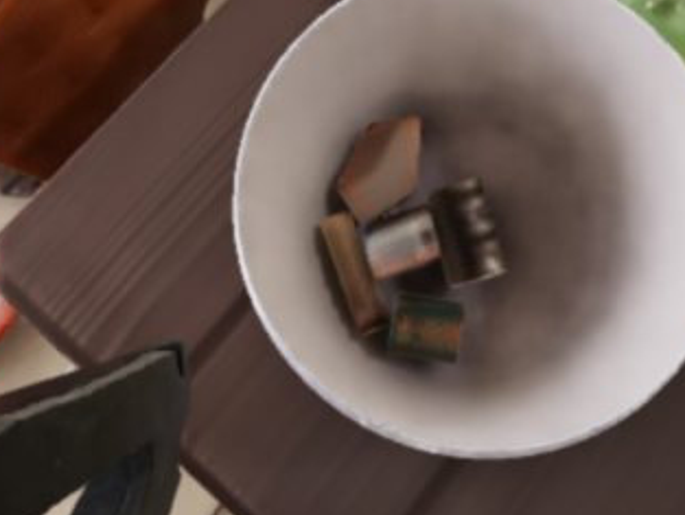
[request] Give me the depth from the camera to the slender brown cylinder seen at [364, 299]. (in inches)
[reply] 6 inches
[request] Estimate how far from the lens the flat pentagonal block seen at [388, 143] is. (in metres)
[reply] 0.15 metres
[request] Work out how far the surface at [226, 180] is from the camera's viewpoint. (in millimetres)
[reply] 170 millimetres
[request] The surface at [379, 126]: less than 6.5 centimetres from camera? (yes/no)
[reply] no
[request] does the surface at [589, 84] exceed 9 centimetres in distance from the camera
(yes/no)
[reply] yes
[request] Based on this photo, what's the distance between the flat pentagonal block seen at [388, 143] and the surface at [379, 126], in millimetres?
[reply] 5 millimetres
